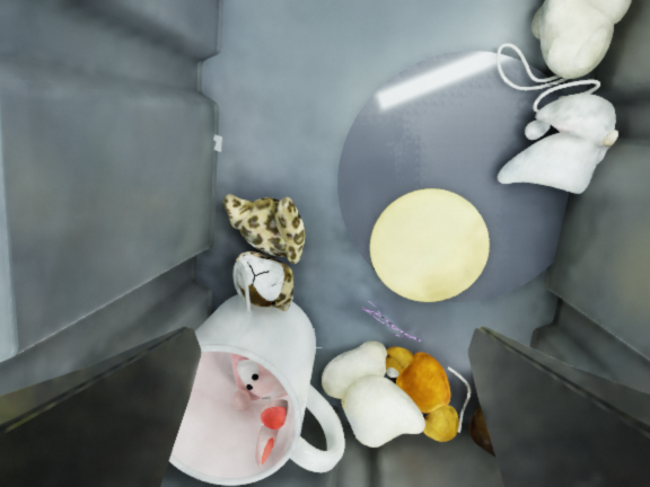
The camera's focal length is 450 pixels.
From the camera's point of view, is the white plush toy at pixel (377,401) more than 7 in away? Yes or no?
yes
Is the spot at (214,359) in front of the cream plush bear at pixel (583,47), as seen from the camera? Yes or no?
no
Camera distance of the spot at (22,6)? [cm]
14.5 cm
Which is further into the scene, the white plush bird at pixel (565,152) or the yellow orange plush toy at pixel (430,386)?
the yellow orange plush toy
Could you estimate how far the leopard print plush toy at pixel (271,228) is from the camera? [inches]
10.3 in
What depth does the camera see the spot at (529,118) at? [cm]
25.8 cm
